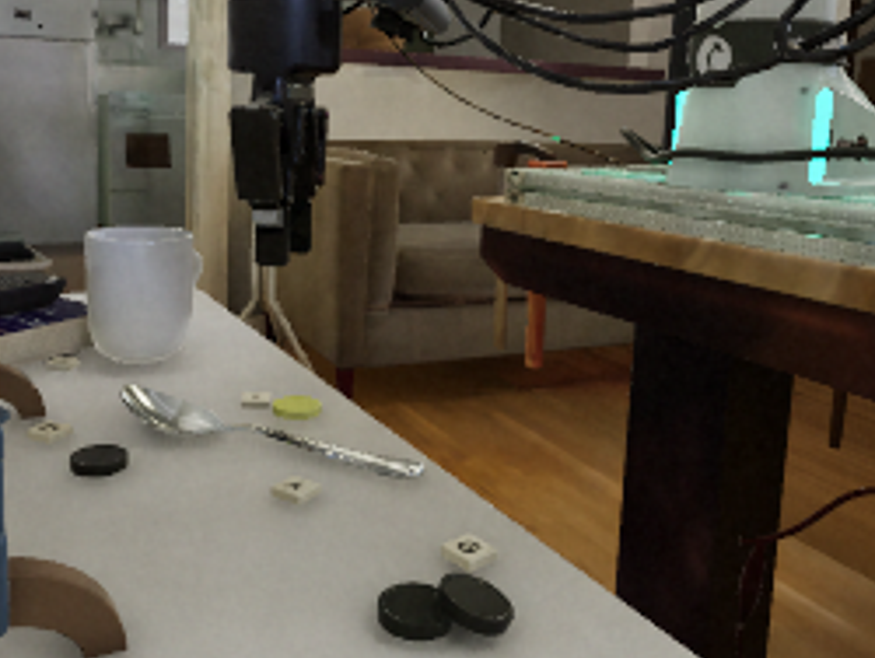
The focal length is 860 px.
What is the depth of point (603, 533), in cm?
171.6
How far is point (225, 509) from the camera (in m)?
0.437
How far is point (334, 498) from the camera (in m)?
0.453
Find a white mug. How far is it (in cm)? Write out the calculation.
Position in the image: (159, 313)
Opposite edges: (87, 295), (191, 295)
Apparent size = 191 − 87 = 104 px
Real size ≈ 7.8 cm
Distance = focal length × real size / apparent size = 860 × 7.8 / 104 = 64.5 cm
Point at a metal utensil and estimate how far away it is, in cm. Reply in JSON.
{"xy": [173, 418], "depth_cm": 54.6}
